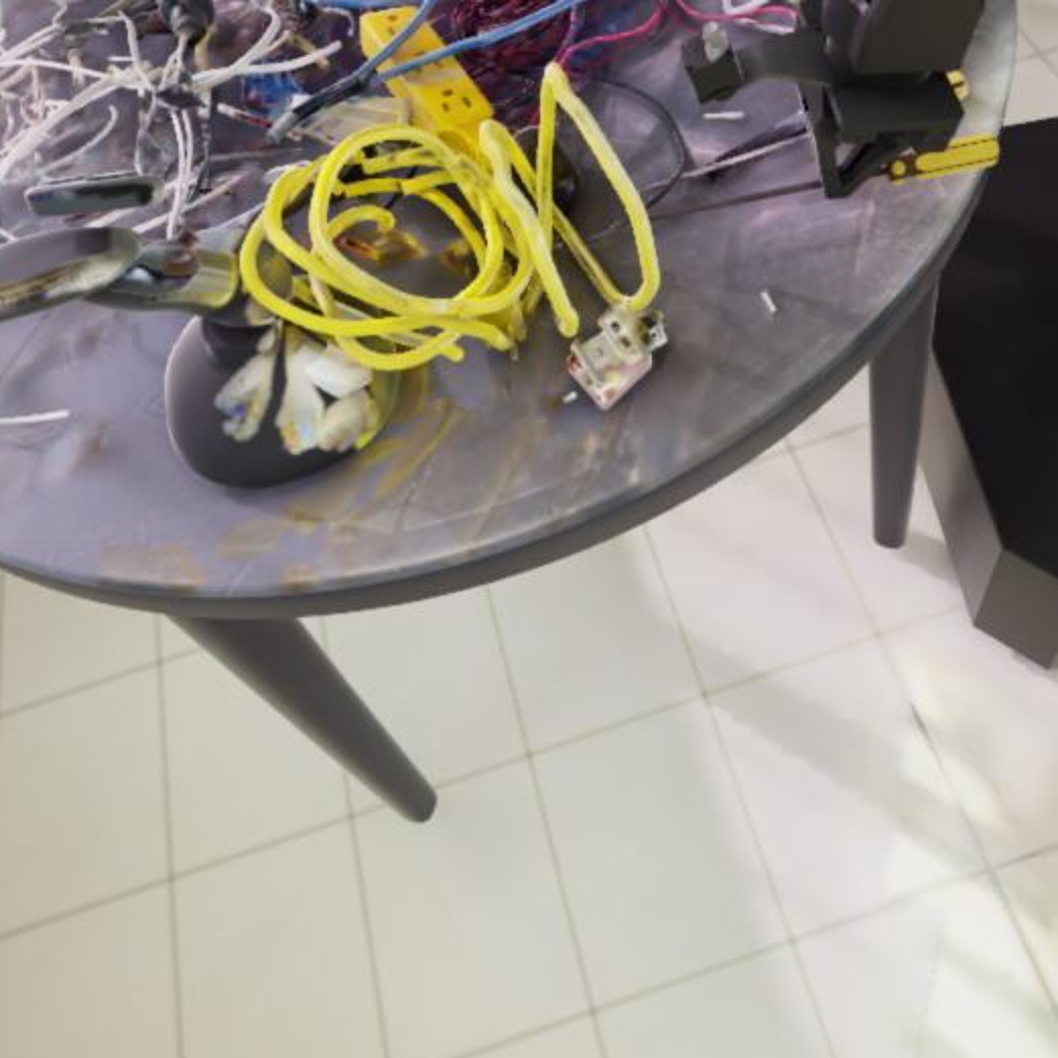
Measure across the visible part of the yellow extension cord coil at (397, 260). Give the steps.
Real size ≈ 20.0 cm
Endpoints: (272, 311), (624, 170)
Size in the image = √((624 - 272)² + (311 - 170)²) = 379 px
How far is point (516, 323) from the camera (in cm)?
62.5
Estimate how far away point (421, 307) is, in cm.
56.5
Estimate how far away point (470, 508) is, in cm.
58.7
